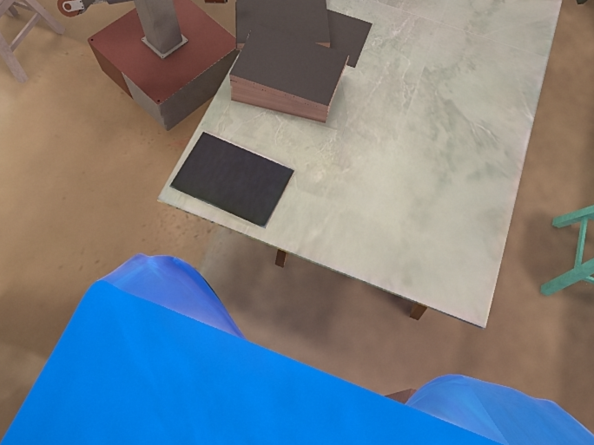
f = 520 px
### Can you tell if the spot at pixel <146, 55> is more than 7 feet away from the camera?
yes

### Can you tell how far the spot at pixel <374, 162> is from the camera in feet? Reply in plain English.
The spot at pixel <374, 162> sits about 6.4 feet away.

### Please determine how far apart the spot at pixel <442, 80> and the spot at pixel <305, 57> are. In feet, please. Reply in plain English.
Roughly 2.0 feet.

